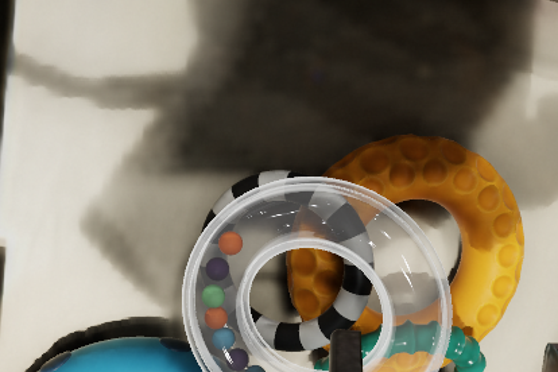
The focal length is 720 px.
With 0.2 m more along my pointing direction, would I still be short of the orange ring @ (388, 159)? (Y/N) N
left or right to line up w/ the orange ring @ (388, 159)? Left, as far as I can tell.
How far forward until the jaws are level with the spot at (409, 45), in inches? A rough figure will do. Estimated 4 in.
